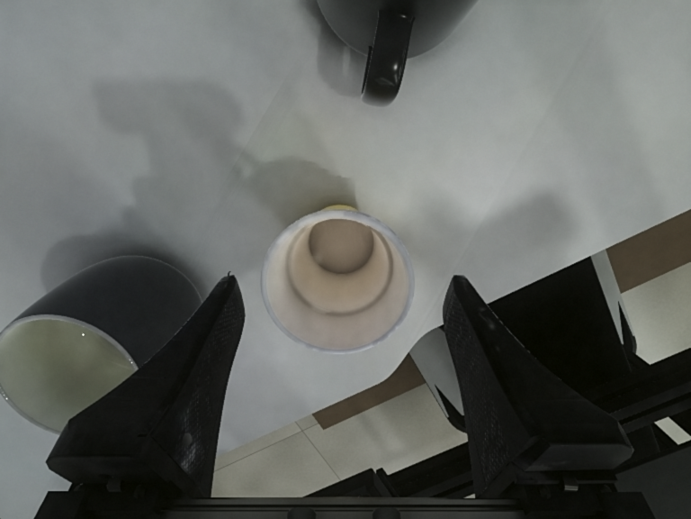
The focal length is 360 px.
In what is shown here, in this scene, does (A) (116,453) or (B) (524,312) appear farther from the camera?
(B) (524,312)

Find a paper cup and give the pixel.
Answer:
(339,255)

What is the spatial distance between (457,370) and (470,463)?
0.864 ft

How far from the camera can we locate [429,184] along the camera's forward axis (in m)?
0.243

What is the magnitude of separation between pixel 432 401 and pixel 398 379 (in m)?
0.144

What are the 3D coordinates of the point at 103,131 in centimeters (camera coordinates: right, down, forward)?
(-15.5, -8.2, 23.0)

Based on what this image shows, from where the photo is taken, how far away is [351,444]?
122.0 cm

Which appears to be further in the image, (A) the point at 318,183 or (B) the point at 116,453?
(A) the point at 318,183

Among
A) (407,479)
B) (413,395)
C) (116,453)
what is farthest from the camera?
(413,395)

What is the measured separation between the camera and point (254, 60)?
218 mm

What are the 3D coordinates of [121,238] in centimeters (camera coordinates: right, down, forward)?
(-15.9, -1.5, 25.3)

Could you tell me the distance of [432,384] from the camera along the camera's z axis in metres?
0.927

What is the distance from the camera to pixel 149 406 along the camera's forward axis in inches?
3.49

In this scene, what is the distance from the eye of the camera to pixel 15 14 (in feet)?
0.685

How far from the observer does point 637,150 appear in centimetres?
23.7

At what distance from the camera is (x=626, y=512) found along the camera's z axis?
84mm

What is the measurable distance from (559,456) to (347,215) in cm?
11.2

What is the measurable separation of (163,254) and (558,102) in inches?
11.20
